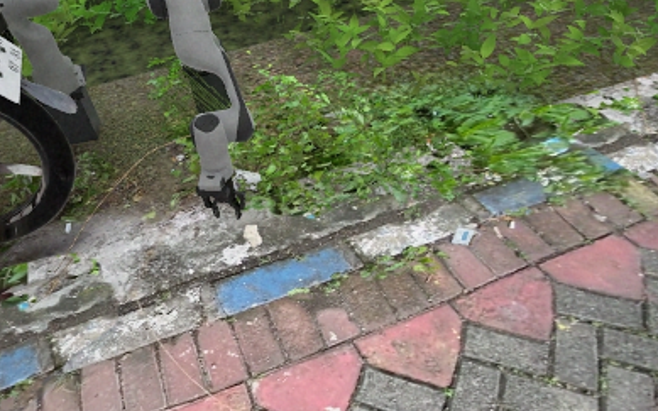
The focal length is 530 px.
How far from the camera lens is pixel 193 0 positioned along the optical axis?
1.460 meters

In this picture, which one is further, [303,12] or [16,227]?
[303,12]

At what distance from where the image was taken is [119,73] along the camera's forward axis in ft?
7.983

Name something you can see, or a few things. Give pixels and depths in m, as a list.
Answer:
- motorcycle component (36,92): 1.313 m
- green weeds (285,154): 1.783 m

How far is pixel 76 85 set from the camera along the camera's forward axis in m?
1.965

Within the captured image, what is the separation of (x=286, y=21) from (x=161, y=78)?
106.3 centimetres

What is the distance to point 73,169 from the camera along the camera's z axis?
1492 millimetres

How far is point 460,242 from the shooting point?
1640mm

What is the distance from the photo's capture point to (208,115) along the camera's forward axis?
144.4 centimetres

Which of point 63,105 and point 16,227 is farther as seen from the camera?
point 16,227

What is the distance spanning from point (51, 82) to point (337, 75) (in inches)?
40.76

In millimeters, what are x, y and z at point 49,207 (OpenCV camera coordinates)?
(-832, 5, 1522)

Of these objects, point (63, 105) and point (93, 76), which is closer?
point (63, 105)

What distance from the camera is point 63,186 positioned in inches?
58.86

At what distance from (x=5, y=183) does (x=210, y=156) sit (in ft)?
3.276

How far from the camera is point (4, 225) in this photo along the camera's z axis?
4.983 ft

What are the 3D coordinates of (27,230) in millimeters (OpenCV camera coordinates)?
(-916, 77, 1544)

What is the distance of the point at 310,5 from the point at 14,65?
5.812 feet
